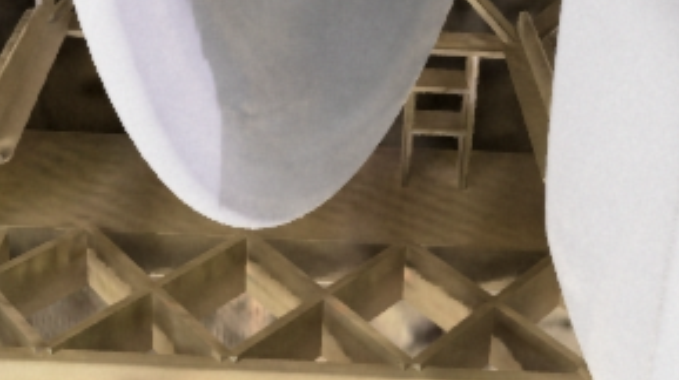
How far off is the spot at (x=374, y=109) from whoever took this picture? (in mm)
about 261 mm
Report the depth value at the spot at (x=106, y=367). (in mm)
about 289 mm
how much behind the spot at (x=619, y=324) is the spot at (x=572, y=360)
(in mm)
about 108 mm
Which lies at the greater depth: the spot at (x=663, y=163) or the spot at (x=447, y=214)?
the spot at (x=447, y=214)
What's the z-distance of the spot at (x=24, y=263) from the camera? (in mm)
about 322 mm
